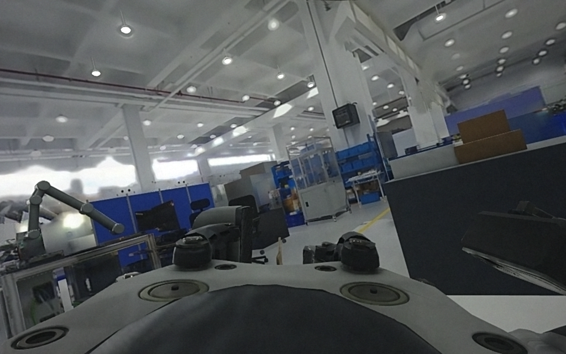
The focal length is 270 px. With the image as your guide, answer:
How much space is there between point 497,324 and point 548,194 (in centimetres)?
70.6

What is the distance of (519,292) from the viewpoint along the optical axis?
3.189 ft

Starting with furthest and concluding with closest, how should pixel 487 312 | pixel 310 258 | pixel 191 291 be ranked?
pixel 487 312 → pixel 310 258 → pixel 191 291

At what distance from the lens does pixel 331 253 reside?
0.10 m

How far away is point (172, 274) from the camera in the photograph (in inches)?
2.54

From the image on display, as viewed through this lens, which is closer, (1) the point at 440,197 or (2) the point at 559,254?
(2) the point at 559,254

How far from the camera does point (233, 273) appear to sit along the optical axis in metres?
0.07

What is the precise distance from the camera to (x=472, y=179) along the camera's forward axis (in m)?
1.01

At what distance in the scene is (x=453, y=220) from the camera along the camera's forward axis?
3.504 feet

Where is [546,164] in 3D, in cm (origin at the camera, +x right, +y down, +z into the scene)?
(85.9, -4.1, 89.2)

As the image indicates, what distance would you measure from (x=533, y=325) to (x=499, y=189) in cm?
68.9

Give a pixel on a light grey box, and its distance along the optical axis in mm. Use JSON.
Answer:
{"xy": [404, 170], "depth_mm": 1242}

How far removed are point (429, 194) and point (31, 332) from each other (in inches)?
48.91

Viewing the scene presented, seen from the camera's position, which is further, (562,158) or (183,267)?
(562,158)

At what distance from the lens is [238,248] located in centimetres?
10.3

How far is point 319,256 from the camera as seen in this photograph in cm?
10.0

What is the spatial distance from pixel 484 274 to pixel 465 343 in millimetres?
1282

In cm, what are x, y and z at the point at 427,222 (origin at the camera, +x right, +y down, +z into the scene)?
(59.4, 18.5, 112.4)

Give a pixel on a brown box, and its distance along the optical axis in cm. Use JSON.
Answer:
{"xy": [507, 144], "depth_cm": 101.5}
